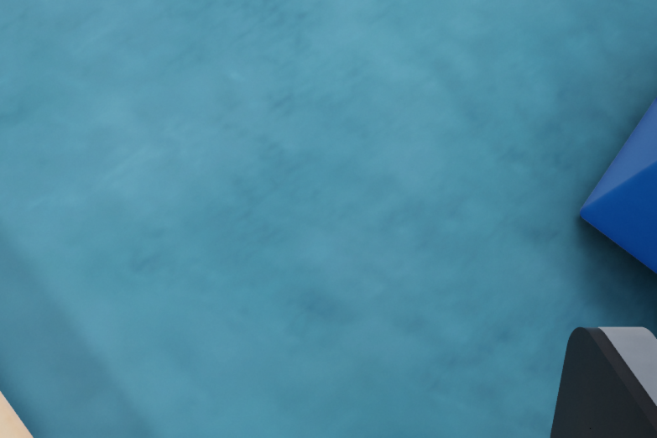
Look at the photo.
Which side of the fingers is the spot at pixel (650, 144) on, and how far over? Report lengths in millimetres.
Roughly 95 mm right.

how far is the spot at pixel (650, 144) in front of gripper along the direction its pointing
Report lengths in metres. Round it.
0.09 m forward.

